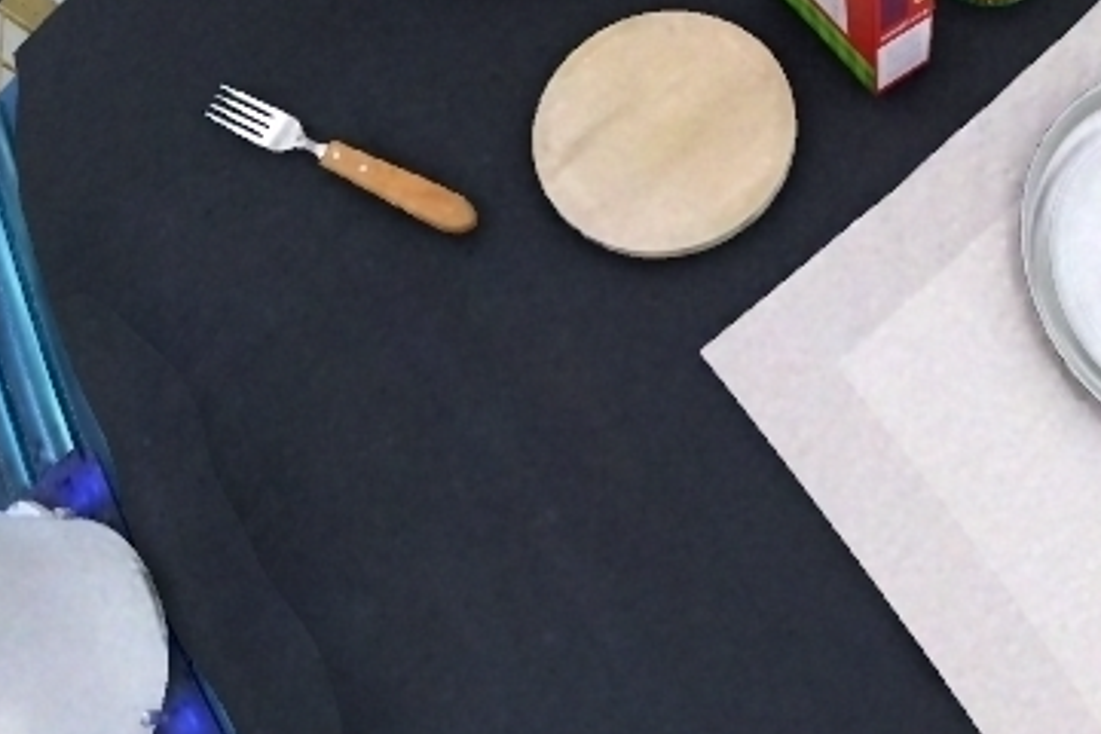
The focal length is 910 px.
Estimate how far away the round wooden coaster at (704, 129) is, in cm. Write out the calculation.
Real size ≈ 12.4 cm
Edges: (532, 134), (795, 134)
Size in the image = 795 - 532 = 263 px
Distance = focal length * real size / size in the image = 910 * 12.4 / 263 = 42.9 cm
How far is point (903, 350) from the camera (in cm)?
34.4
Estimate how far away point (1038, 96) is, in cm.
34.4
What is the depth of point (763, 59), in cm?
39.3
